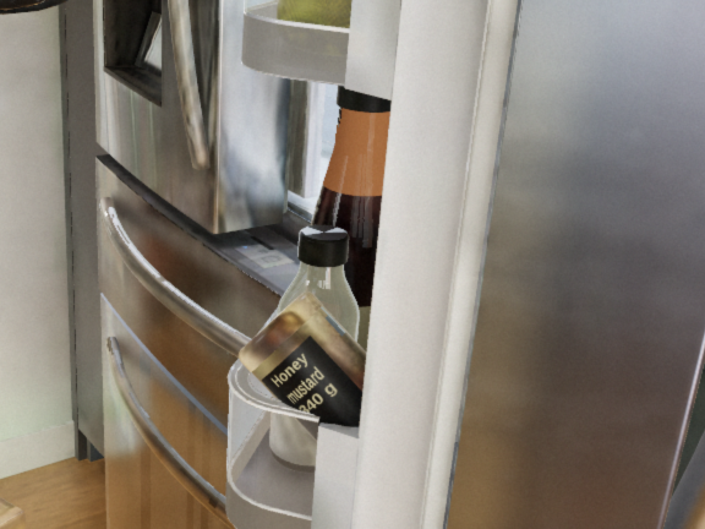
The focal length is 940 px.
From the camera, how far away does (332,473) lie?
51.9cm

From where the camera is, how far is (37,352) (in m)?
2.057

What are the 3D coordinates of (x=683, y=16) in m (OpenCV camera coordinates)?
(0.124, -0.093, 0.354)

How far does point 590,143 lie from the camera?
378mm

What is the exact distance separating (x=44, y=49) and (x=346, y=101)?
1.424 meters

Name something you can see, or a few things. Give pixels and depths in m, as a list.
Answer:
- jar (317,378): 0.516 m

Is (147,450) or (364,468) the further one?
(147,450)

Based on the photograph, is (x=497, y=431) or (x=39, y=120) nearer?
(x=497, y=431)

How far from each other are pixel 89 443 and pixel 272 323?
1.782 meters

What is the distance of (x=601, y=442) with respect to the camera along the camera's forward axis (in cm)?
42.2

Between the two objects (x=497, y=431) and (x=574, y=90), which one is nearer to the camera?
(x=574, y=90)

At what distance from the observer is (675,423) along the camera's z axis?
411mm

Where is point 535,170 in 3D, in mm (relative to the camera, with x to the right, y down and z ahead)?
(75, -38, 386)

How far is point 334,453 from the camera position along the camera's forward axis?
514mm

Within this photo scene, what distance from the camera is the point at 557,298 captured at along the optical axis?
0.403 meters

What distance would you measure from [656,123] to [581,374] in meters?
0.113

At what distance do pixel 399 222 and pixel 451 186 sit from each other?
0.031 m

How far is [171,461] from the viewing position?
1.271 m
